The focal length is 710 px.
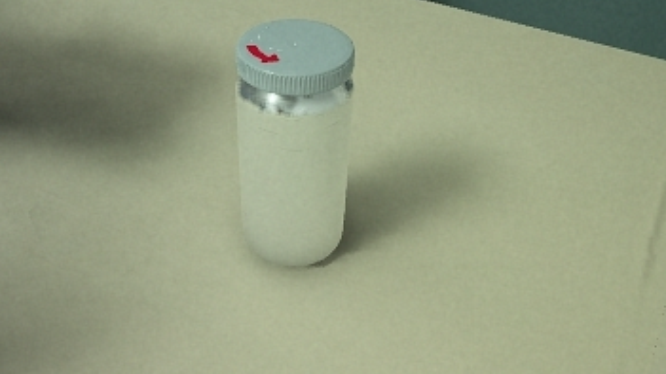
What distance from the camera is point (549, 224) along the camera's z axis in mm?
392

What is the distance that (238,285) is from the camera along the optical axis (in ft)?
1.133

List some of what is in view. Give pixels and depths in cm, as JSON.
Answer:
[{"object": "round grey lid", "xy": [285, 69], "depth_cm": 28.8}]

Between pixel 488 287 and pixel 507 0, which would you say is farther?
pixel 507 0

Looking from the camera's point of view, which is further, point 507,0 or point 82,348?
point 507,0

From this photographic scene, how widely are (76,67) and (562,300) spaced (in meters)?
0.360

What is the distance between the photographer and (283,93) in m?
0.290

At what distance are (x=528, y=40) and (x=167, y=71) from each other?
27.6cm

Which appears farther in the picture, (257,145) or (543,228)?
(543,228)

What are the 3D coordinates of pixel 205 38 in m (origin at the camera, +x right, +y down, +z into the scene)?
(-0.097, -0.113, 0.540)

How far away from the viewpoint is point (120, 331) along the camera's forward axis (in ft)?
1.049

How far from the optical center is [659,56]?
1.004m

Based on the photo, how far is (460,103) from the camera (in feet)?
1.589

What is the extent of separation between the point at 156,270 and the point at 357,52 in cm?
25.5

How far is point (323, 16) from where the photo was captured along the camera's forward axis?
57.7 cm

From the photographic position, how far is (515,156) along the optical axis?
440mm

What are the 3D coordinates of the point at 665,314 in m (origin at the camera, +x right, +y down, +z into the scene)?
(0.160, 0.061, 0.346)
